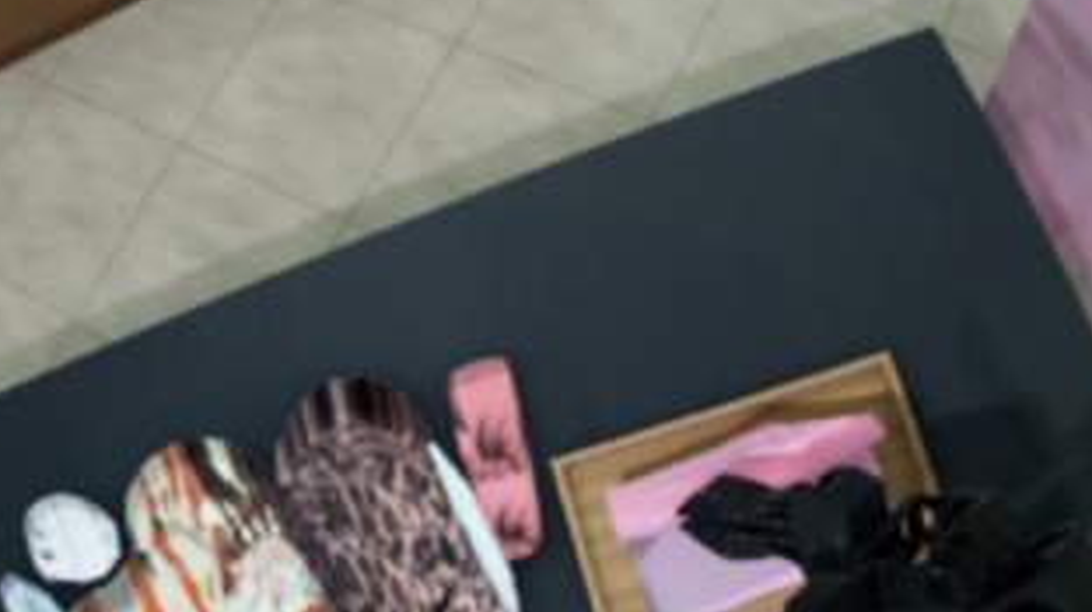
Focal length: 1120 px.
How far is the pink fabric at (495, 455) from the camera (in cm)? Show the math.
True size ~ 20.0 cm
Edges: (475, 363), (518, 559)
Apparent size = sqrt((518 - 475)**2 + (559 - 363)**2) = 201 px
Depth = focal length * true size / apparent size = 1120 * 20.0 / 201 = 111.4 cm
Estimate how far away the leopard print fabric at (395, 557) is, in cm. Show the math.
True size ~ 16.5 cm
Edges: (322, 576), (489, 533)
Apparent size = sqrt((489 - 322)**2 + (576 - 533)**2) = 172 px
Depth = focal length * true size / apparent size = 1120 * 16.5 / 172 = 107.4 cm
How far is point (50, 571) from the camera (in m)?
1.149
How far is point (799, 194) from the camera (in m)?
1.088
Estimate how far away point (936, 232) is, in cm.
104.7
